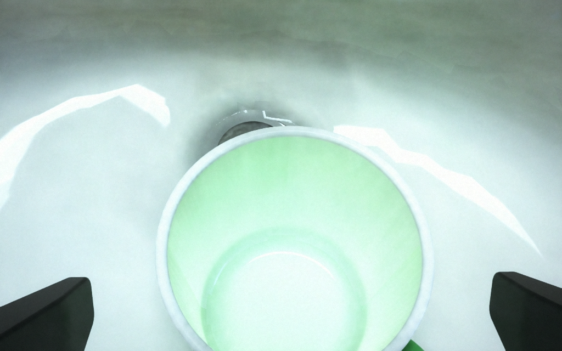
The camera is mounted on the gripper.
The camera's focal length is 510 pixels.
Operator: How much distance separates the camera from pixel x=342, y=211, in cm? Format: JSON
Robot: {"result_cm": 18.7}
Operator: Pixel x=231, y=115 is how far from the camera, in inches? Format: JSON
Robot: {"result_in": 10.1}
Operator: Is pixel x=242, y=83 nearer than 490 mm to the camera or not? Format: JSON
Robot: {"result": true}
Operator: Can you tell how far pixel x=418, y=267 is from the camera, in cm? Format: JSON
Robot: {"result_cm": 14.1}
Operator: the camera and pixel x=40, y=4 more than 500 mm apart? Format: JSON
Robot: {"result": false}
